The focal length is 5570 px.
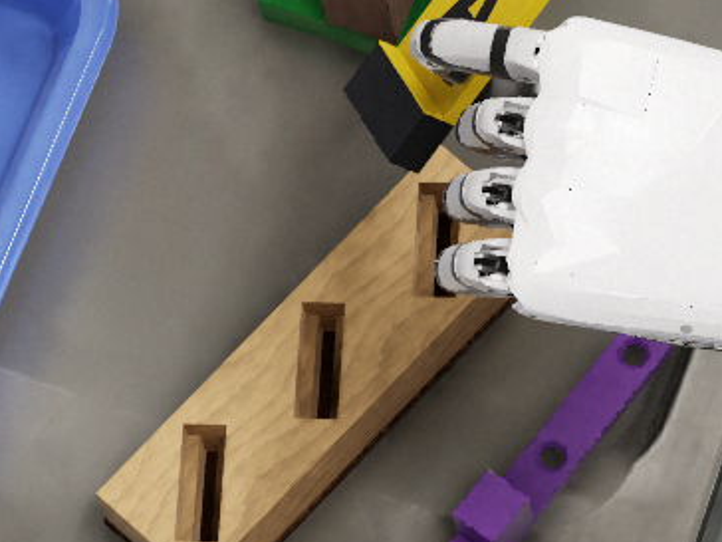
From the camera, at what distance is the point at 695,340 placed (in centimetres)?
151.0

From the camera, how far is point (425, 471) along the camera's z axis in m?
1.73

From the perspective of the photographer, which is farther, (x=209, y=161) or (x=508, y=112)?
(x=209, y=161)

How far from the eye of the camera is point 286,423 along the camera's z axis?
1.71 meters

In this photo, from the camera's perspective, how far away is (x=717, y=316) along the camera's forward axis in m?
1.48

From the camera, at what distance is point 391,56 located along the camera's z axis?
157.7cm

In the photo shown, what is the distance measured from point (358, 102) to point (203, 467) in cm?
19.0

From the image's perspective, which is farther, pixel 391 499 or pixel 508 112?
pixel 391 499

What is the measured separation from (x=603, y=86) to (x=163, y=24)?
339mm

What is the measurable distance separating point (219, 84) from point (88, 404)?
0.375ft

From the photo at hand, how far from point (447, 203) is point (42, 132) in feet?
0.86

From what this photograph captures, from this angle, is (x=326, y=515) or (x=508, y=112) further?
(x=326, y=515)

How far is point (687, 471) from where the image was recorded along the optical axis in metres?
1.72

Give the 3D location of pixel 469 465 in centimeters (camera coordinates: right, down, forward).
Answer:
(3.4, 6.0, 172.9)

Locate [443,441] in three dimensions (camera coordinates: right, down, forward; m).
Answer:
(0.026, 0.053, 1.732)

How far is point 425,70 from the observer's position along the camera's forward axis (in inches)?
61.94

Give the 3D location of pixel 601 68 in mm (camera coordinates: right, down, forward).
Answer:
(64, -54, 1481)

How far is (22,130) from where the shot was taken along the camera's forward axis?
1.78 m

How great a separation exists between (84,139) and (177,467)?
0.429 feet

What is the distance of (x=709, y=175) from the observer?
148.0cm

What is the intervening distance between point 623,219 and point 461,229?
25.0cm
